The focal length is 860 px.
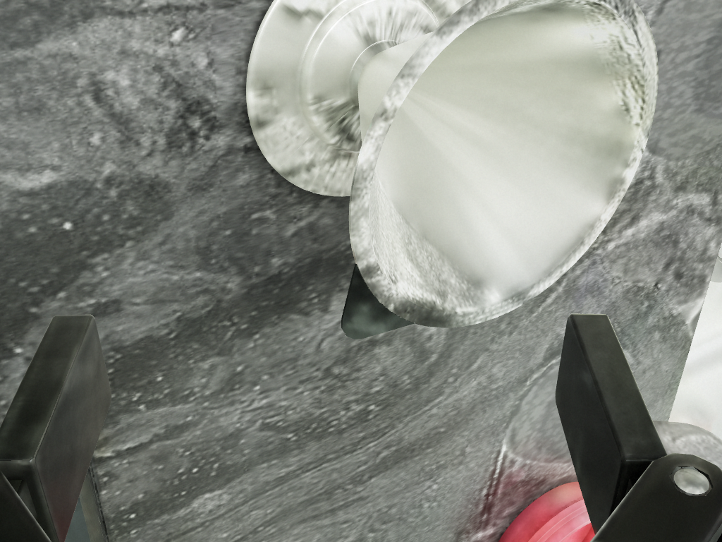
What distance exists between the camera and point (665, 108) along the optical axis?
0.408 meters

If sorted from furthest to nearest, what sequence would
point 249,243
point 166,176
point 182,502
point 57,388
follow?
point 182,502, point 249,243, point 166,176, point 57,388

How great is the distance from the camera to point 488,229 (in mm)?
286

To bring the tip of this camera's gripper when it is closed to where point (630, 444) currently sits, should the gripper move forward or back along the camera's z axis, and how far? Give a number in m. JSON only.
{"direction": "back", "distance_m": 0.044}

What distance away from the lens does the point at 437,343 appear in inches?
15.96

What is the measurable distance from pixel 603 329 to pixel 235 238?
0.187m

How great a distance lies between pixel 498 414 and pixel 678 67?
198 mm

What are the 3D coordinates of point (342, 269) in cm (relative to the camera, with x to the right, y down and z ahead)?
(-0.8, 0.0, 35.0)

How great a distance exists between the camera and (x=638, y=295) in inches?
18.81

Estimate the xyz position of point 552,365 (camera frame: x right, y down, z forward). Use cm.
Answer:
(10.4, 5.2, 46.7)

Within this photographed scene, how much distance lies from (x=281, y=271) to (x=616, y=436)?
0.217 metres

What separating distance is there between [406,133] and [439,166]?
1.7 centimetres

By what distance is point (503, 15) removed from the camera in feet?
0.786

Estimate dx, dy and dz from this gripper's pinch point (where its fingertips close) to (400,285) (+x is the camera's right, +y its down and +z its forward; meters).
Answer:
(0.017, -0.004, 0.080)

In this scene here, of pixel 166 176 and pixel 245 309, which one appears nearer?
pixel 166 176

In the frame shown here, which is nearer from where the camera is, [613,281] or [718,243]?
[613,281]

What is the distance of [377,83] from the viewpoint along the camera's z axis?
9.96 inches

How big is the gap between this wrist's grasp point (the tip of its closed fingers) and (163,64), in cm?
13.1

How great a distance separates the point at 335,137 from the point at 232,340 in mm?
92

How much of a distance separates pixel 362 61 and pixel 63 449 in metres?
0.187

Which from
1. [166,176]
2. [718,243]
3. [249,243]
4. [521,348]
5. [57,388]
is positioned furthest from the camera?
[718,243]

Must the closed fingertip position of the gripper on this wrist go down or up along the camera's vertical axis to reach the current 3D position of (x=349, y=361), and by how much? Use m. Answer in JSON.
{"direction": "down", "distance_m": 0.032}

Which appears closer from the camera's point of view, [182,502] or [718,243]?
[182,502]

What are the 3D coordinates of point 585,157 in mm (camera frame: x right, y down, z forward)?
(73, -37, 280)

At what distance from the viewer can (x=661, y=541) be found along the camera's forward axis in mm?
109

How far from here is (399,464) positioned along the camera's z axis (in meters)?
0.438

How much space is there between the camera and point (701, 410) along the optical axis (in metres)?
0.765
